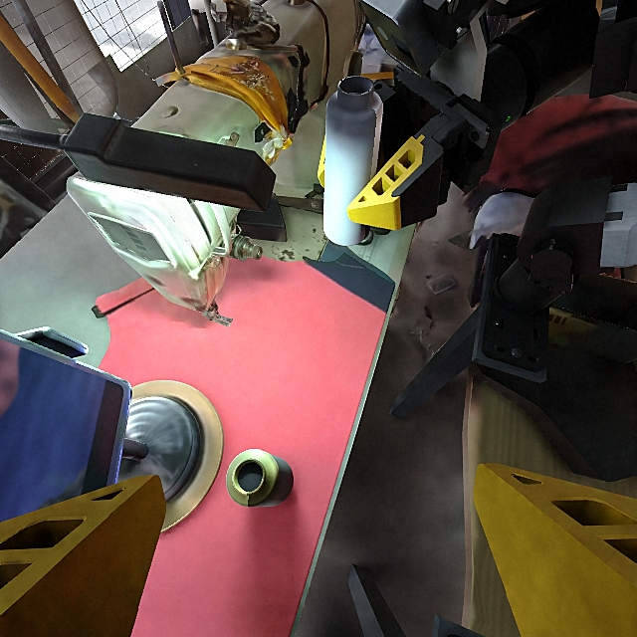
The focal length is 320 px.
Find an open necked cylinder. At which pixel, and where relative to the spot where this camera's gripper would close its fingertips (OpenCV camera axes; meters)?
(348, 116), offset (0.017, -0.160, 0.090)

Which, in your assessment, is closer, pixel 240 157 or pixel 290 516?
pixel 240 157

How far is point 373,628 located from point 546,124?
1187 millimetres

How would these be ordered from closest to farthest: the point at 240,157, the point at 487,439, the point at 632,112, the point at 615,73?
the point at 240,157 → the point at 615,73 → the point at 487,439 → the point at 632,112

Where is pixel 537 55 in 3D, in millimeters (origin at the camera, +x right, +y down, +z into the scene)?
(143, -172, 206)

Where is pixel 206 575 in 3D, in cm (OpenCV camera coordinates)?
(-9.8, 22.6, 27.7)

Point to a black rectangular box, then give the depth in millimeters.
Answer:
(152, 154), 136 millimeters

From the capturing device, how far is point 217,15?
0.856 ft

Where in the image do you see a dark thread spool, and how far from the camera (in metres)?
(262, 488), 0.211 metres

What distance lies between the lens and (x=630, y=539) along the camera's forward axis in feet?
0.178

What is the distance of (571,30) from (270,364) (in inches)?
14.37

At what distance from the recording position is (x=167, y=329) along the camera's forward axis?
1.278 feet

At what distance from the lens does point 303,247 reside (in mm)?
456

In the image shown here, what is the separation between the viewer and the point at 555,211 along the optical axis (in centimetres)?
29.7

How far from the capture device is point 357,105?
178 mm

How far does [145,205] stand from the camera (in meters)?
0.196

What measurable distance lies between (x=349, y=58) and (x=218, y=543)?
0.586 meters

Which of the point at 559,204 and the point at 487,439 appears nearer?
the point at 559,204

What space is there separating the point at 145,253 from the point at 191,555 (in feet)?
0.877

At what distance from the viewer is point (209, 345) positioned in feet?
1.246
